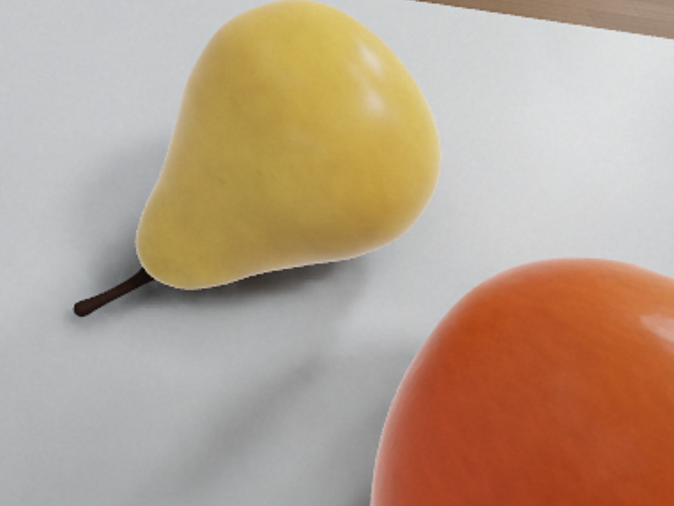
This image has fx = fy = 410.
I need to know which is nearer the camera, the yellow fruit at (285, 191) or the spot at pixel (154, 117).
yellow fruit at (285, 191)
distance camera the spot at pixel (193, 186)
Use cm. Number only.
10.0
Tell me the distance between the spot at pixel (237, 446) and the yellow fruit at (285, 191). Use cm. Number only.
6.4
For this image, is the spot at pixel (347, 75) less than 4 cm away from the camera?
No
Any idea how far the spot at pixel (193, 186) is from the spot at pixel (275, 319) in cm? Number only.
4.7
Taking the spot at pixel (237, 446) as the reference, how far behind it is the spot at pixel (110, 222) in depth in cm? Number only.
3.4
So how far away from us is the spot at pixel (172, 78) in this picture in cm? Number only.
18.5
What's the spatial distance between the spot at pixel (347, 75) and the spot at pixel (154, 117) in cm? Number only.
11.6
